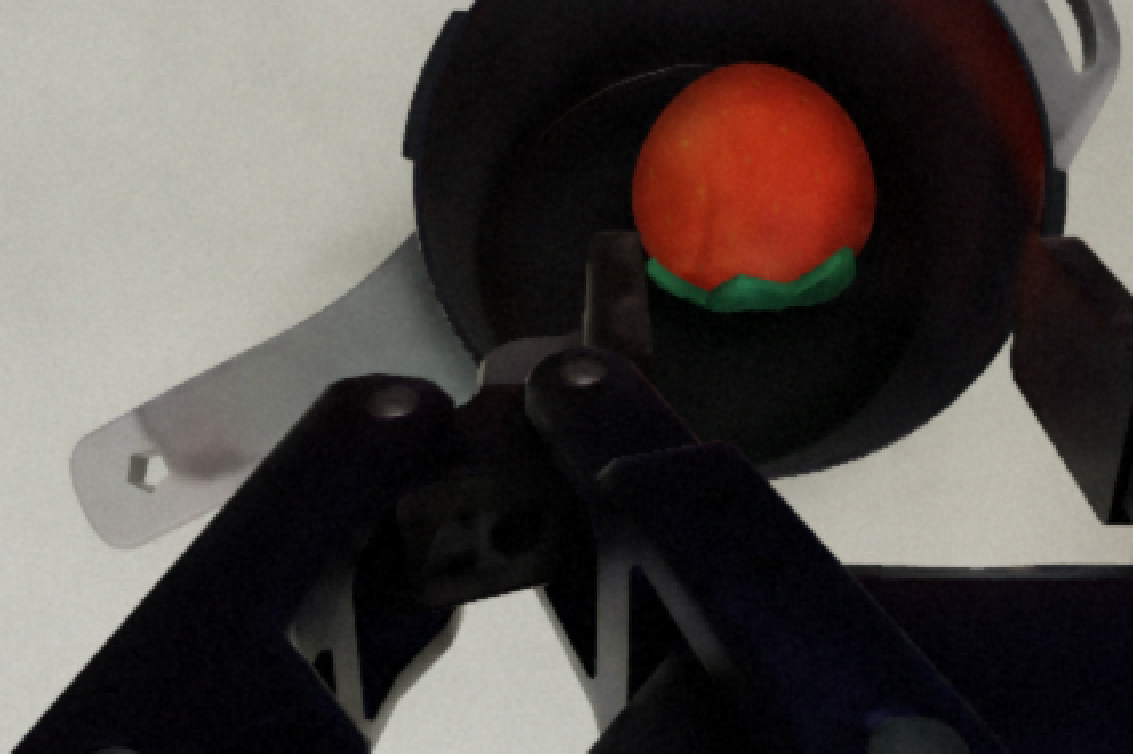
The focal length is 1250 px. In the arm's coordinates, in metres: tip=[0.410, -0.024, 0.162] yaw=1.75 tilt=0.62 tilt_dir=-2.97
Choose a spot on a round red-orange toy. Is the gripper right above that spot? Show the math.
Round red-orange toy: at (753, 235)
Where the gripper would land: (729, 379)
Offset right in the picture ≈ 0.000 m
Offset up in the picture ≈ 0.023 m
Picture right, in the arm's axes = (cos(yaw), sin(yaw)) = (cos(1.75), sin(1.75)) = (-0.178, 0.984)
Picture up, in the arm's axes = (-sin(yaw), cos(yaw)) = (-0.984, -0.178)
Move = offset right · picture right + offset up · picture up = 0.000 · (-0.178, 0.984) + 0.023 · (-0.984, -0.178) = (-0.023, -0.004) m
Target = tip + move = (0.410, -0.024) + (-0.023, -0.004) = (0.387, -0.028) m
Length of the move = √((-0.023)² + (-0.004)²) = 0.023 m
Lined up (within 0.02 m)? 0.023 ≥ 0.02, so no
